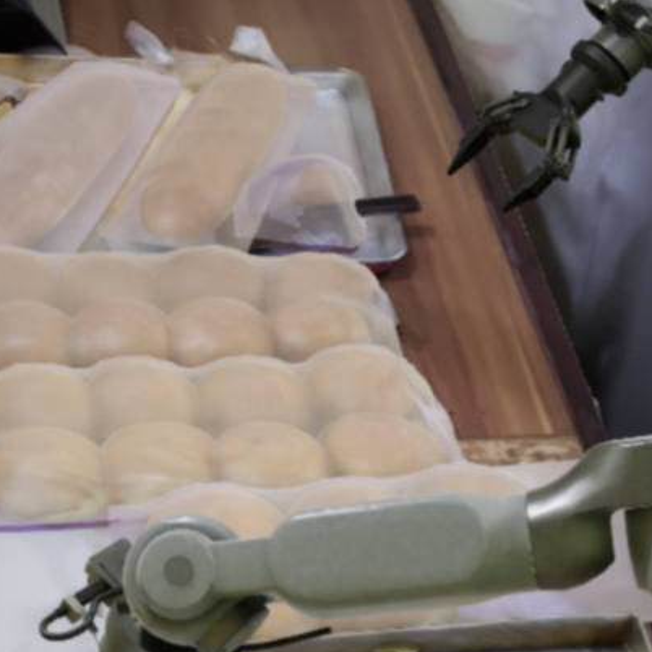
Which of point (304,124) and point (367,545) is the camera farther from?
point (304,124)
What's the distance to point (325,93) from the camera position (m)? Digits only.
3.05
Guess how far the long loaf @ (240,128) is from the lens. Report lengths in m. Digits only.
2.82
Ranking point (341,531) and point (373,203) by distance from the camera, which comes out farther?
point (373,203)
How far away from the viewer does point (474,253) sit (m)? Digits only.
2.75
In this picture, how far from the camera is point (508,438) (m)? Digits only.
2.45
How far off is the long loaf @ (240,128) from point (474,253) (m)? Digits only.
0.31
